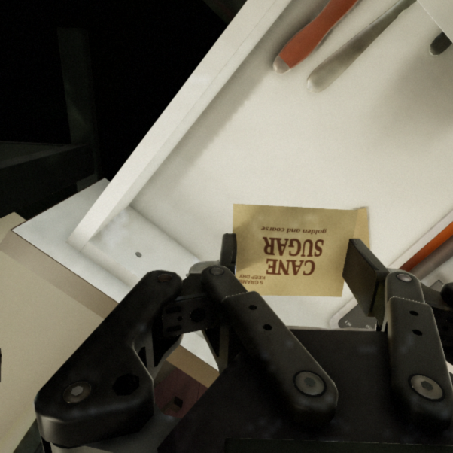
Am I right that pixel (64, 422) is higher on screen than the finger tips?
No.
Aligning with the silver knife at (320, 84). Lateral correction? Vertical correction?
To line the gripper up with the silver knife at (320, 84), it should move 4.4 cm to the right and 8.8 cm up.
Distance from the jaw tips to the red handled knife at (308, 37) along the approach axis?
Along where the gripper points, the separation between its tips and the red handled knife at (308, 37) is 13.6 cm.
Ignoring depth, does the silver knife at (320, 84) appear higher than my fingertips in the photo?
Yes.
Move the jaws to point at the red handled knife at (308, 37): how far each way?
Pointing the fingers straight at the red handled knife at (308, 37) calls for a shift of 3.0 cm to the right and 12.4 cm up.
